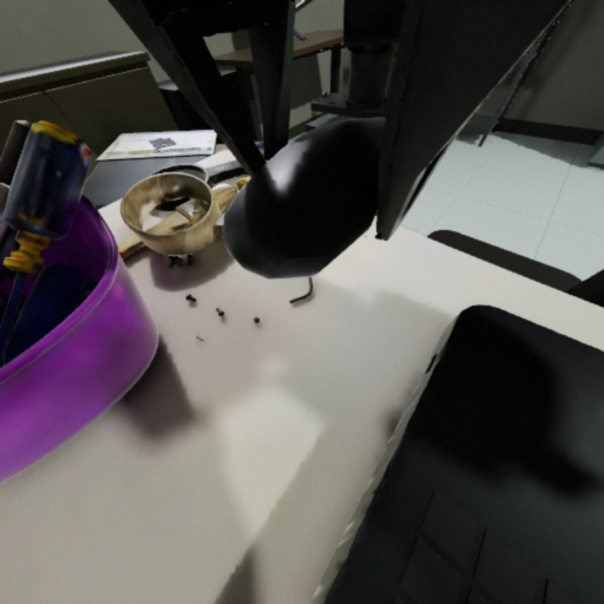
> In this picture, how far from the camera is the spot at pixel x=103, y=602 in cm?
9.7cm.
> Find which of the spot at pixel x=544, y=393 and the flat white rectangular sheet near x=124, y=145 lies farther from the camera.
The flat white rectangular sheet near x=124, y=145.
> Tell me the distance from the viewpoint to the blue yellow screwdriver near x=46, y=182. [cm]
10.7cm.
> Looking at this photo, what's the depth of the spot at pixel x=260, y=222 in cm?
7.5cm.
